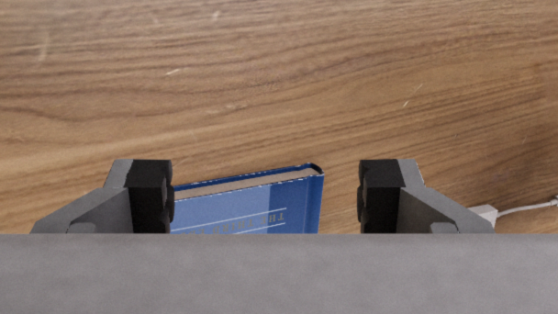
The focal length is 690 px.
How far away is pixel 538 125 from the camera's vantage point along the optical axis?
2.092 feet

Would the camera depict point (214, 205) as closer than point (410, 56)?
Yes

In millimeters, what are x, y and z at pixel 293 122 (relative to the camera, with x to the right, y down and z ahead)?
(11, -25, 507)

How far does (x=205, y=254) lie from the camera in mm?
128

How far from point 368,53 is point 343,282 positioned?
406 millimetres

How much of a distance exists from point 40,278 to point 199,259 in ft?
0.09

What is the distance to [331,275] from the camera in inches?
4.87

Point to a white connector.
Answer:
(479,210)

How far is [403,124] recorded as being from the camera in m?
0.56

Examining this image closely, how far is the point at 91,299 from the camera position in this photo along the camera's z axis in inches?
4.65

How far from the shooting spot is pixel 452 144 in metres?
0.60

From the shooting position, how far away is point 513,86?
60.0cm

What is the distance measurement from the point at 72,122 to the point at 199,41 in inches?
3.77

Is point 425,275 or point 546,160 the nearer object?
point 425,275

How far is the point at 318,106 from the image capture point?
1.678ft

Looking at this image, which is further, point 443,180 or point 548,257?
point 443,180

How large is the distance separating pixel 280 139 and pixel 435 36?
0.486 feet

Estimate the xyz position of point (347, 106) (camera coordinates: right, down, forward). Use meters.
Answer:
(0.052, -0.038, 0.524)
